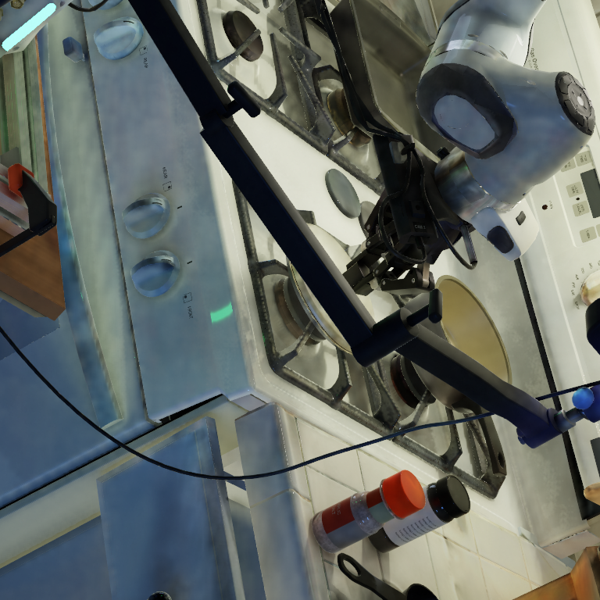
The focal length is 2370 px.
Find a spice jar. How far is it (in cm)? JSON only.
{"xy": [346, 530], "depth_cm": 237.2}
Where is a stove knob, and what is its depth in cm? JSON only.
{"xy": [165, 273], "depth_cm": 251.7}
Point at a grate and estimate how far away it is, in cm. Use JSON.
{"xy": [335, 156], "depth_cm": 288.4}
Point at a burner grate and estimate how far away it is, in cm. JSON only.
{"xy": [313, 137], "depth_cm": 284.9}
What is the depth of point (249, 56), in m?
2.852
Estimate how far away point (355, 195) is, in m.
2.880
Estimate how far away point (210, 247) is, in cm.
252.6
